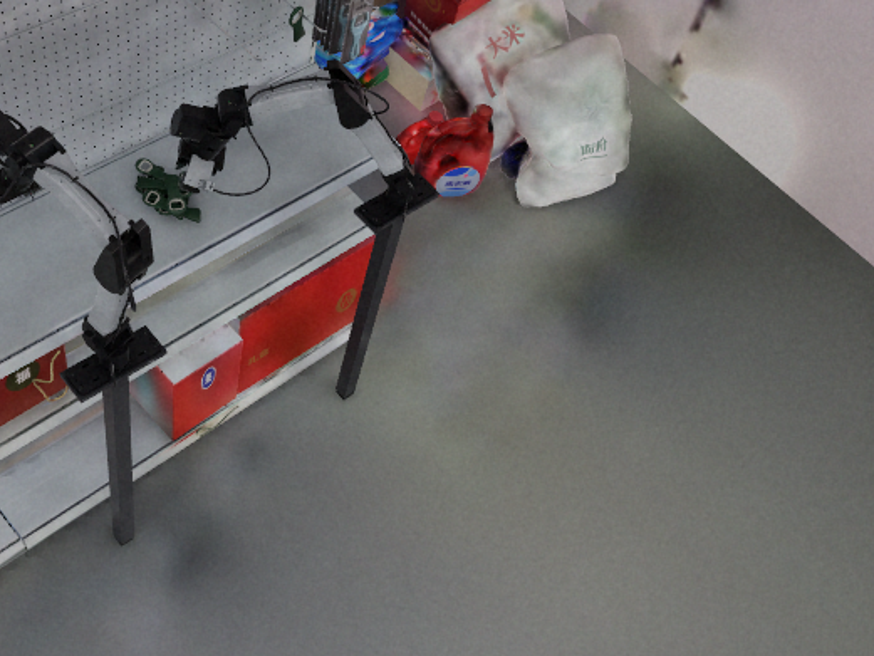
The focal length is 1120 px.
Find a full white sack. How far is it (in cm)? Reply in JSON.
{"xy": [579, 146], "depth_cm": 386.5}
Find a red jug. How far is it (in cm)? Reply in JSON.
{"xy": [470, 148], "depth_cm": 375.6}
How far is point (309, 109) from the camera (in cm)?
283.9
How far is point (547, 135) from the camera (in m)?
3.827
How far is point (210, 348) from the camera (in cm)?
288.8
